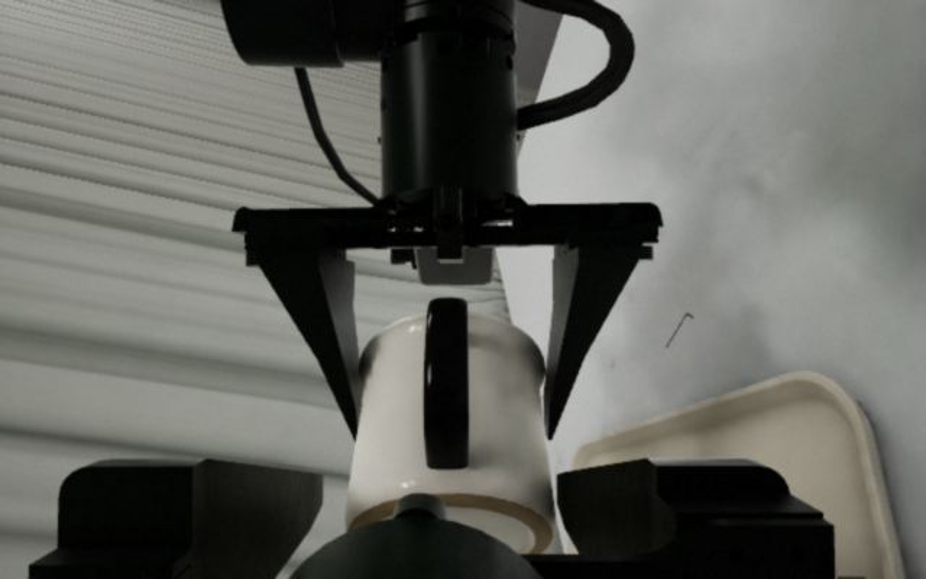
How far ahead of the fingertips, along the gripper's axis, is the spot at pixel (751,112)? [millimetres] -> 109mm
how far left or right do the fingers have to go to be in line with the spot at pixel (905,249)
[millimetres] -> 175mm right
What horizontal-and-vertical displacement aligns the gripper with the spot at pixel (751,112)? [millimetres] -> 173mm right, then 174mm up
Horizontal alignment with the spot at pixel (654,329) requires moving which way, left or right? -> right
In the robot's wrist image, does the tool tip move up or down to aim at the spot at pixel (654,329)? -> up
